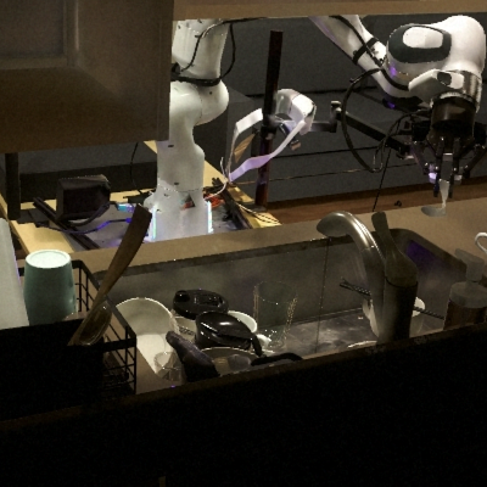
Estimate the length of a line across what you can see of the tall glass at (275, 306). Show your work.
Physical size ≈ 13.1 cm
Edge pixels: (275, 281), (275, 346)
Size in pixels = 346 - 281 = 65 px
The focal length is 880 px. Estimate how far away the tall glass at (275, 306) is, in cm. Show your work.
Distance = focal length · physical size / size in pixels = 880 · 13.1 / 65 = 177.4 cm
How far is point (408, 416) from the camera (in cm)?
129.4
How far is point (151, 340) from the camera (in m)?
1.648
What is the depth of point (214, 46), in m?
1.885
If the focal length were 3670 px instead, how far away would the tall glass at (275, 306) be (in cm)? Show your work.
Distance = focal length · physical size / size in pixels = 3670 · 13.1 / 65 = 739.6 cm
